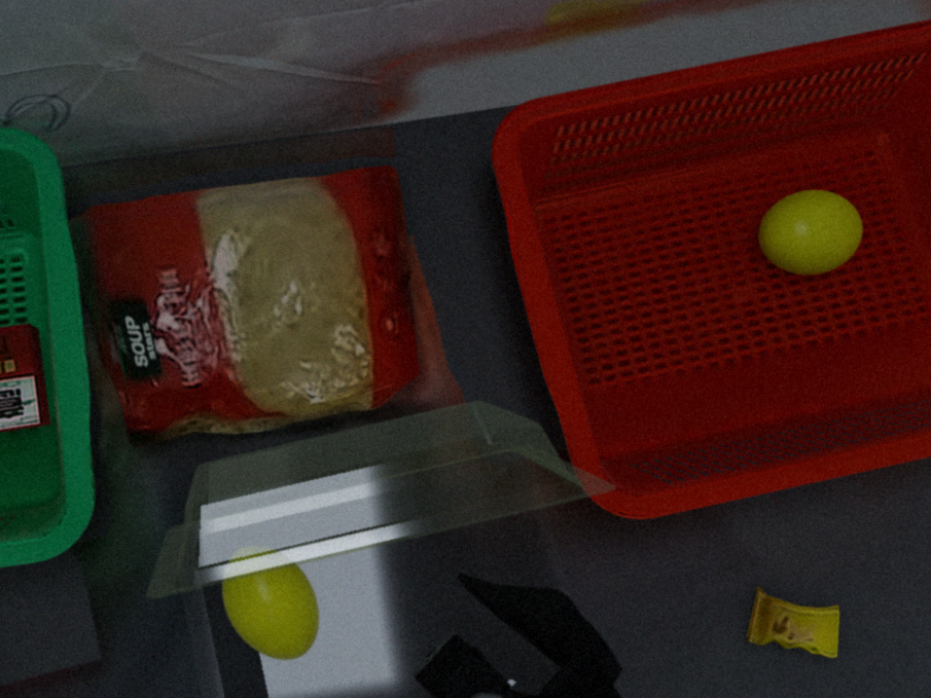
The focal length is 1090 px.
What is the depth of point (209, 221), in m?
0.719
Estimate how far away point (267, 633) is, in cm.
64.7
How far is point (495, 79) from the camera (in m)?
0.775
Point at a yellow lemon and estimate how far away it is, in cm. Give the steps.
Position in the image: (821, 228)
Edges: (759, 232), (861, 232)
Size in the image = 861 - 759 = 102 px
Real size: about 6.3 cm
Distance from the camera = focal length * real size / size in the image = 1090 * 6.3 / 102 = 67.3 cm
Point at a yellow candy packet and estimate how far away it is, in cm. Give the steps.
Position in the image: (766, 622)
Edges: (752, 613), (838, 633)
Size in the image = sqrt((838 - 752)^2 + (633 - 613)^2) = 88 px
Real size: about 5.6 cm
Distance from the camera = focal length * real size / size in the image = 1090 * 5.6 / 88 = 69.4 cm
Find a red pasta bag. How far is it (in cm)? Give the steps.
Position in the image: (216, 314)
Edges: (94, 329), (410, 286)
Size in the image = sqrt((410 - 94)^2 + (329 - 286)^2) = 319 px
Real size: about 21.1 cm
Distance from the camera = focal length * real size / size in the image = 1090 * 21.1 / 319 = 72.1 cm
